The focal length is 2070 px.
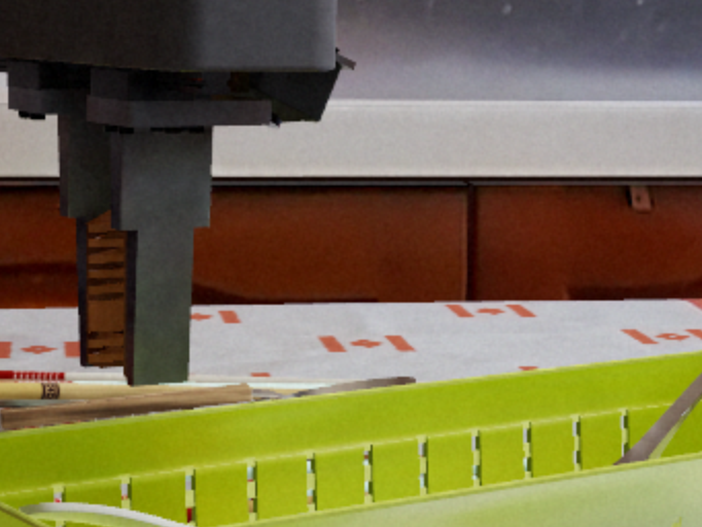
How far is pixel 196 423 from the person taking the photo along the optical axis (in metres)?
0.574

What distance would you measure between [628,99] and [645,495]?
2.329 ft

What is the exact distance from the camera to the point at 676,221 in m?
1.176

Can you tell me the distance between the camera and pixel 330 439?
0.599 m

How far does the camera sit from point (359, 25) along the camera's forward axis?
117.9 centimetres

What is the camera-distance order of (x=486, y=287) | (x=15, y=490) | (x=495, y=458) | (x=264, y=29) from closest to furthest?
(x=264, y=29) → (x=15, y=490) → (x=495, y=458) → (x=486, y=287)

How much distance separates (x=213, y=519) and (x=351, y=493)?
0.047 meters

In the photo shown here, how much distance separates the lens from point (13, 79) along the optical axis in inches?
21.34

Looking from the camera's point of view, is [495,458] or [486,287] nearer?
[495,458]

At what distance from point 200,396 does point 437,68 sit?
491 millimetres

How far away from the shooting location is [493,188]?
1.158 m

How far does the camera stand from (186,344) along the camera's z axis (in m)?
0.518

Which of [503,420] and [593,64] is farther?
[593,64]

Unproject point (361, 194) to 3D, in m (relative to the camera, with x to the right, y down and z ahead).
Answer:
(0.006, -0.038, 1.148)

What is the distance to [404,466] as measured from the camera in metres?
0.614

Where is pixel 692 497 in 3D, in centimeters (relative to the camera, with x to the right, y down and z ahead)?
(8.7, 6.0, 52.9)

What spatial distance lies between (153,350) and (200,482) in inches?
2.84
